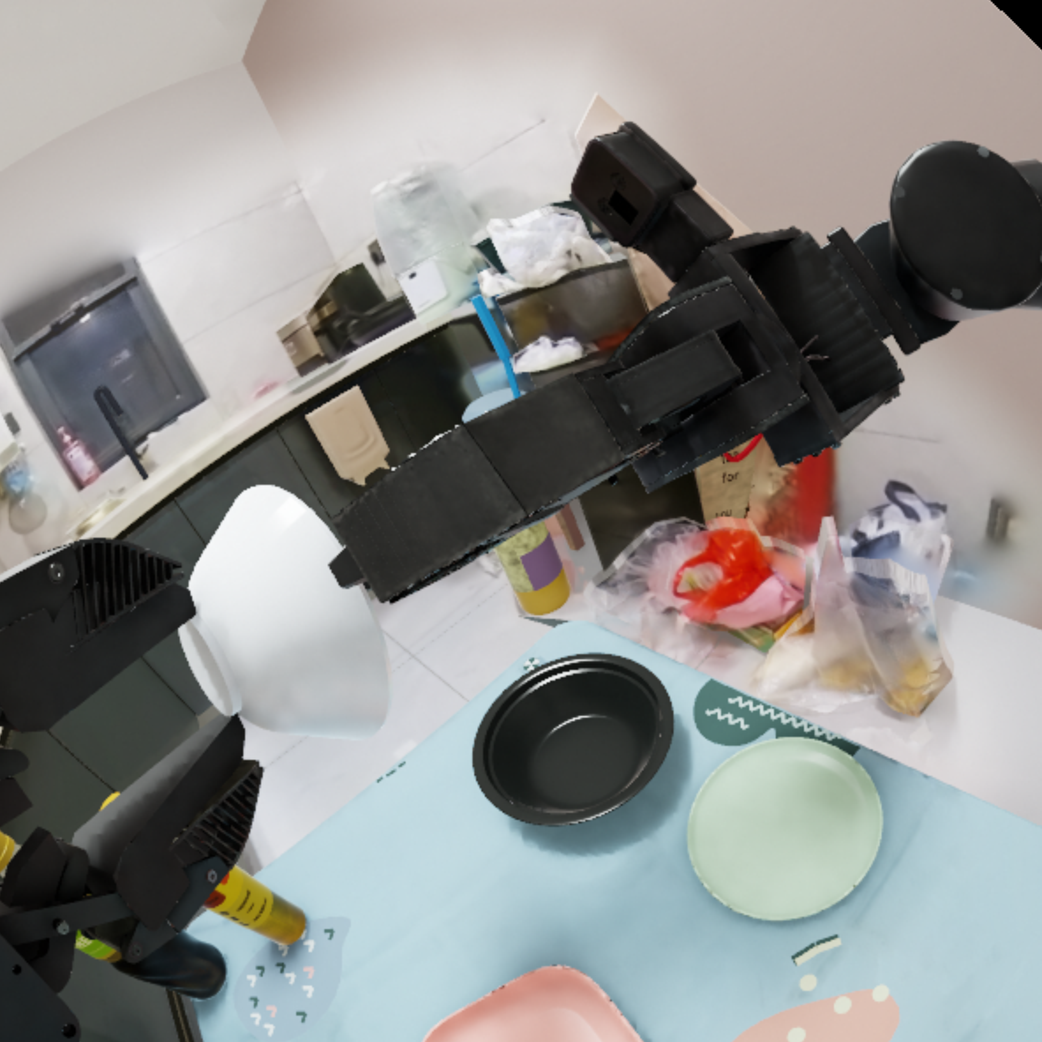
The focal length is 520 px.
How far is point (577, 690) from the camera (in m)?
0.442
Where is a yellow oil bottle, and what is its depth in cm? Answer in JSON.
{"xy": [237, 900], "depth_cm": 30.8}
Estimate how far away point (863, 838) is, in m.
0.249
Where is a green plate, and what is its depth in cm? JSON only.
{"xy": [815, 815], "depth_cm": 28.1}
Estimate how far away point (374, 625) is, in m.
0.163
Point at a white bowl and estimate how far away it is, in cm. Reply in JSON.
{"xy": [274, 547], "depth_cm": 16.1}
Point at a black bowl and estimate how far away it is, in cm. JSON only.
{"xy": [563, 764], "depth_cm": 40.9}
